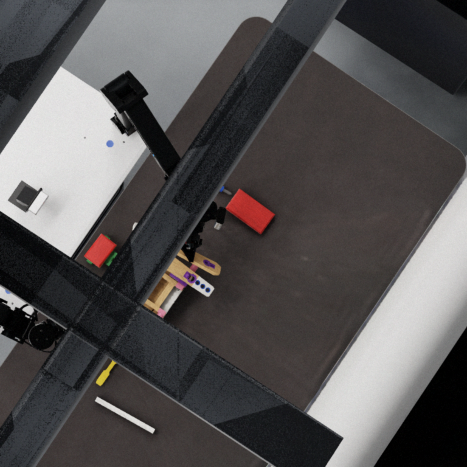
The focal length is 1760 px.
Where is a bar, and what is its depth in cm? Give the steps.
Position in the image: (101, 402)
Endpoints: (96, 398), (153, 431)
Size in pixels = √((153 − 96)² + (431 − 398)²) = 66 px
True size ≈ 17.1 cm
Distance = focal length × true size ÷ size in pixels = 1760 × 17.1 ÷ 66 = 456.0 cm
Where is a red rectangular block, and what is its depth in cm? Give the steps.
Position in the image: (245, 203)
Endpoints: (232, 198), (268, 224)
Size in pixels = √((268 − 232)² + (224 − 198)²) = 44 px
True size ≈ 11.7 cm
Distance = focal length × true size ÷ size in pixels = 1760 × 11.7 ÷ 44 = 468.0 cm
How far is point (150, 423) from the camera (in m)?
4.572
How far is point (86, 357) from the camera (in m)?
2.395
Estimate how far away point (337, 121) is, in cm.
468.5
